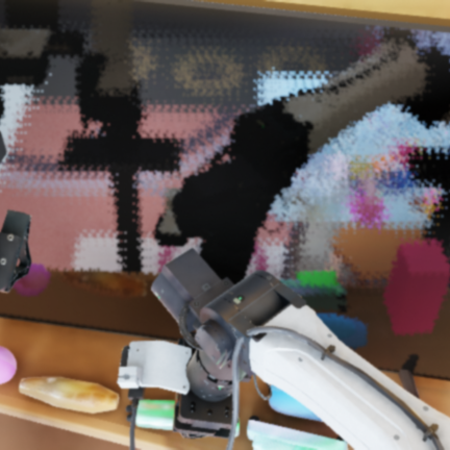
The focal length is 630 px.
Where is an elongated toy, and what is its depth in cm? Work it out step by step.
Pixel: (90, 393)
Edges: (19, 385), (118, 402)
Span in the image = sqrt((118 - 19)^2 + (402 - 385)^2) = 100 px
Physical span: about 12.9 cm
Distance from the camera = focal length * physical span / span in the image = 630 * 12.9 / 100 = 81.3 cm
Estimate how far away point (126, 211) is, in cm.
66.4
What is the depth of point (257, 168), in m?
0.590
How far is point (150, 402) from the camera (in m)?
0.783
